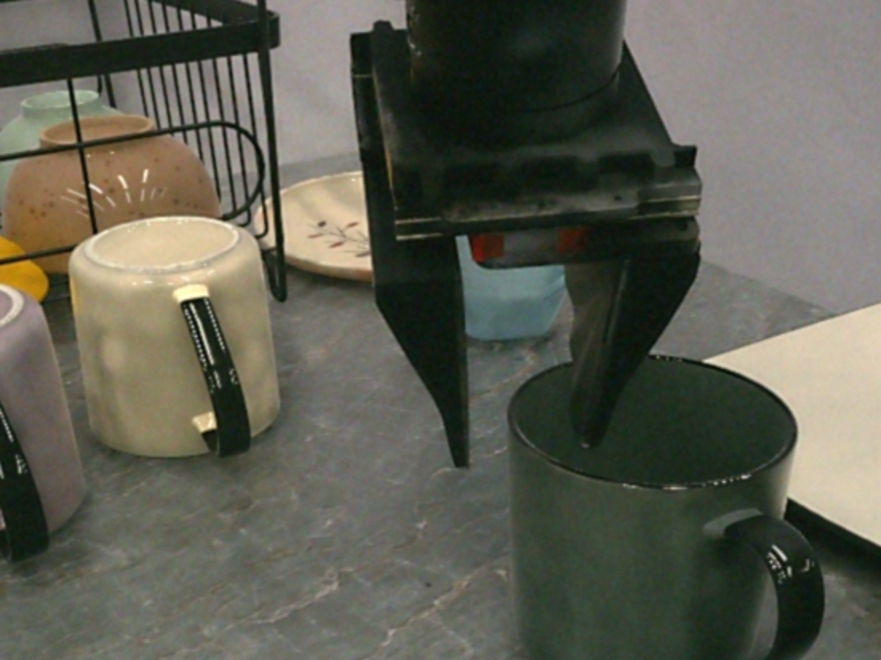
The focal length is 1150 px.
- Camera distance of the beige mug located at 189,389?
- 50.2 centimetres
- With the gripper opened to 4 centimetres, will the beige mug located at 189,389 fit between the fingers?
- nope
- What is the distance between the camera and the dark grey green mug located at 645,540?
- 33.5 centimetres
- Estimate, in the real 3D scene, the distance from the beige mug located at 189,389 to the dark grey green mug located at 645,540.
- 24.4 centimetres
